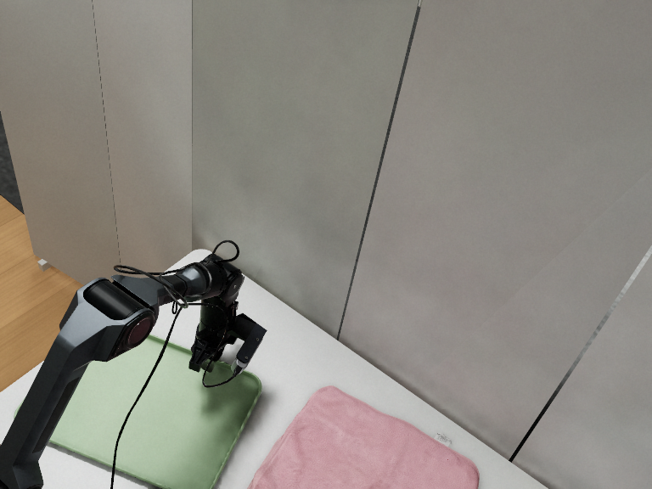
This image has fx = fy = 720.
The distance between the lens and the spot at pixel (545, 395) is one hundred twenty centimetres.
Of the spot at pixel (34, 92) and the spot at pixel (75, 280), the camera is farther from the spot at pixel (75, 280).
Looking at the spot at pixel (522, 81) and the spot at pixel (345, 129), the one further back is the spot at pixel (345, 129).
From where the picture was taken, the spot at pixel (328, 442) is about one hundred twenty-nine centimetres away.
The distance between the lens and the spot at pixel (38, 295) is two hundred thirty-five centimetres.
